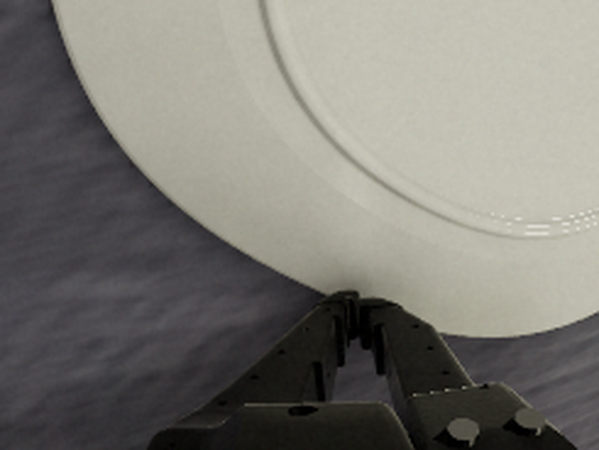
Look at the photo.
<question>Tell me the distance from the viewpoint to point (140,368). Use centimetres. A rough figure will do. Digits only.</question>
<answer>17</answer>
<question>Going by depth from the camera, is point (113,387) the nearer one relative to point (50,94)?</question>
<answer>no</answer>
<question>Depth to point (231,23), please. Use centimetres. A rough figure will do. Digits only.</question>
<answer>13</answer>
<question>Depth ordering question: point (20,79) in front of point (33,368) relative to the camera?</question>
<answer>yes</answer>
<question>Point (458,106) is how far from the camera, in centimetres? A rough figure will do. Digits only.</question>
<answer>14</answer>
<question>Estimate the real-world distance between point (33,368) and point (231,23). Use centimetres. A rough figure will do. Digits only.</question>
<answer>10</answer>
